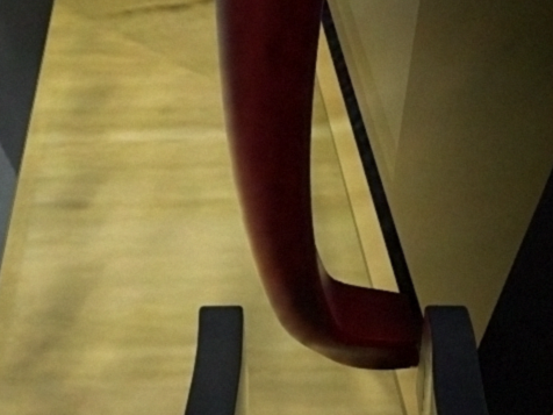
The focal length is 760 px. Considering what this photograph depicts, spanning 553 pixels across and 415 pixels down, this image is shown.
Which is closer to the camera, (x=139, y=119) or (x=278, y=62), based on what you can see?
(x=278, y=62)

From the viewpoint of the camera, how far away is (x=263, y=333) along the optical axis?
306 millimetres

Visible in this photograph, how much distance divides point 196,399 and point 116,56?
1.006ft

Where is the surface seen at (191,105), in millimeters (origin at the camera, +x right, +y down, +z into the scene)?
(-41, -50, 372)

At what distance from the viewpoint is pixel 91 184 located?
1.142 feet

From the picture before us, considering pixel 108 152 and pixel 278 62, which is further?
pixel 108 152

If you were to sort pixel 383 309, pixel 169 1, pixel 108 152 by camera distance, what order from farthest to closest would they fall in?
pixel 169 1, pixel 108 152, pixel 383 309

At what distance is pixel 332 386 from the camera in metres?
0.293

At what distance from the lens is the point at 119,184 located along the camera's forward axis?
0.348m

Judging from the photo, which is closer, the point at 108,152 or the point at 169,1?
the point at 108,152

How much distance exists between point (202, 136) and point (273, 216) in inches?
9.06

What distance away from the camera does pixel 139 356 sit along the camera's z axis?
0.992ft

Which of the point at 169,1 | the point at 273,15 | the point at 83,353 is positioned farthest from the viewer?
the point at 169,1

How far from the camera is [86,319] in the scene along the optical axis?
0.312m

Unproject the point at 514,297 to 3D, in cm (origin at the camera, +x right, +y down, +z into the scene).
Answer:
(4.1, 1.5, 13.0)

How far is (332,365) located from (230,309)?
0.179 m

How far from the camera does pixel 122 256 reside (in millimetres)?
327

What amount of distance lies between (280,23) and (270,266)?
0.064m

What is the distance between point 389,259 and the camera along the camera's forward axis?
0.719 feet

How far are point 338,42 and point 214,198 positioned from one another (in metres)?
0.101

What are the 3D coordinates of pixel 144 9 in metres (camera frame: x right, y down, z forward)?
(-0.070, -0.105, 0.410)

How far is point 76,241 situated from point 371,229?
147mm

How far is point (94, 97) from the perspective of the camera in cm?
37.7
